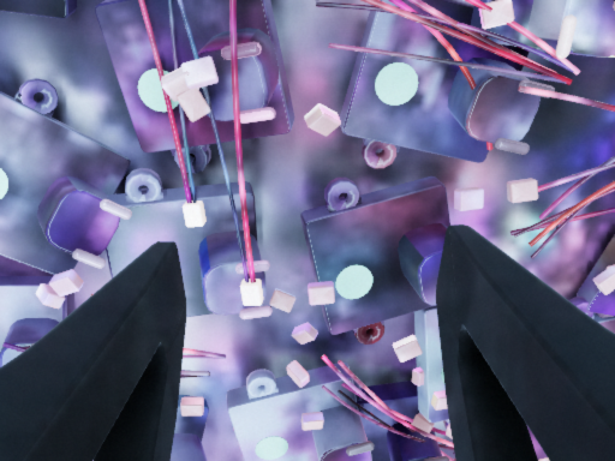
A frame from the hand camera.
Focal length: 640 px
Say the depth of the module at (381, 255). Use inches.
~6.5 inches
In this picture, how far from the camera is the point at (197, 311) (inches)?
~6.6 inches
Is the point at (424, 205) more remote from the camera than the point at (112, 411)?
yes
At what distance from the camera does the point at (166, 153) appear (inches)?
~6.5 inches
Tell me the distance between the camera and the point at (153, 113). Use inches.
~5.8 inches
